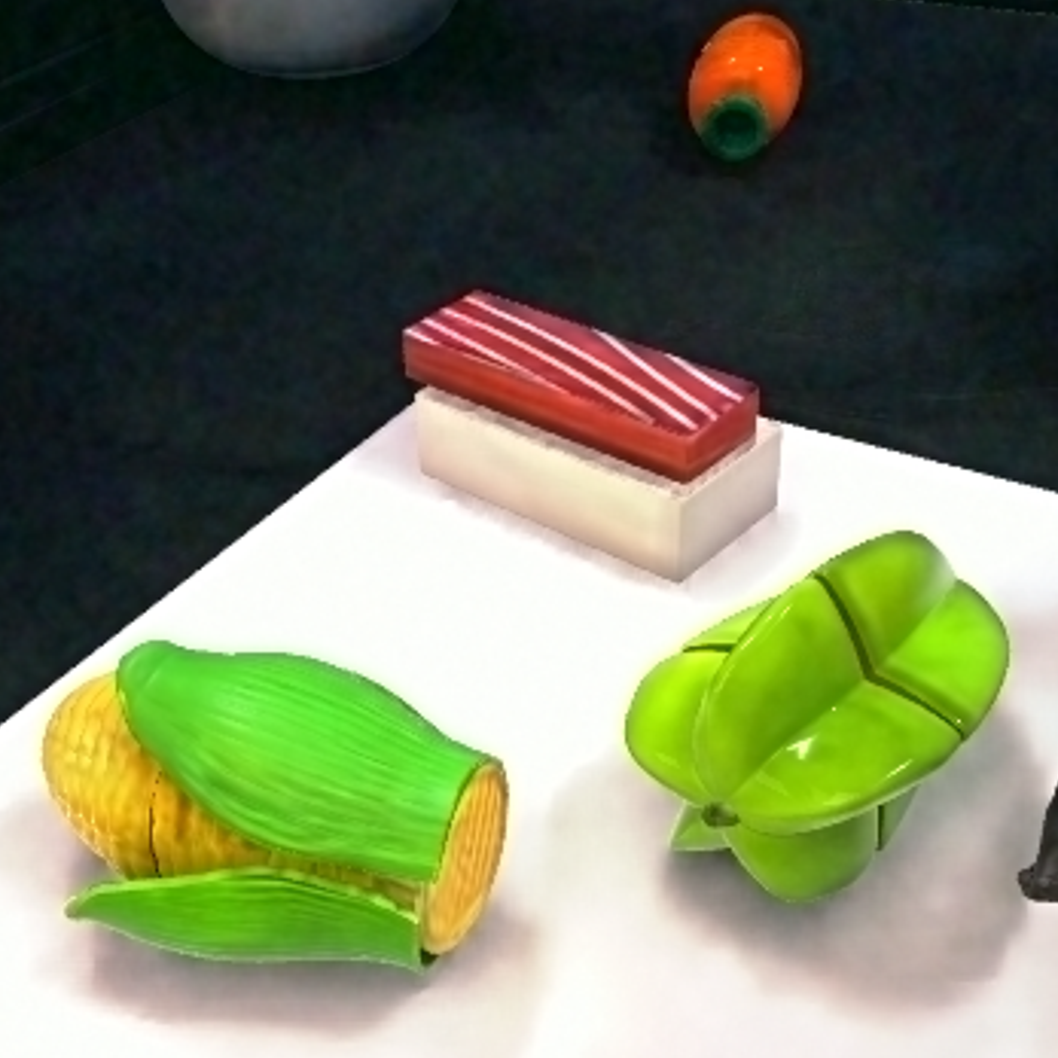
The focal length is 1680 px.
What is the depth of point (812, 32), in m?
0.638
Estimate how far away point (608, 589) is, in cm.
33.6
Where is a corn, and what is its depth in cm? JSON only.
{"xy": [251, 931], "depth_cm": 23.9}
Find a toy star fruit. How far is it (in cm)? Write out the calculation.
Position in the image: (803, 711)
Opposite edges: (687, 652), (874, 853)
Span in the image = √((874 − 687)² + (853 − 652)²) = 275 px
Physical span ≈ 4.3 cm
Depth = focal length × physical span / span in the image = 1680 × 4.3 / 275 = 26.3 cm
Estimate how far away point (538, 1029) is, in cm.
24.6
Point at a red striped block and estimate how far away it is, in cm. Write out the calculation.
Position in the image: (568, 364)
Opposite edges: (408, 328), (743, 442)
Span in the image = √((743 − 408)² + (442 − 328)²) = 354 px
Physical span ≈ 7.7 cm
Depth = focal length × physical span / span in the image = 1680 × 7.7 / 354 = 36.5 cm
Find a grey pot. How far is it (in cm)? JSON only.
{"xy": [355, 10], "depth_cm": 58.2}
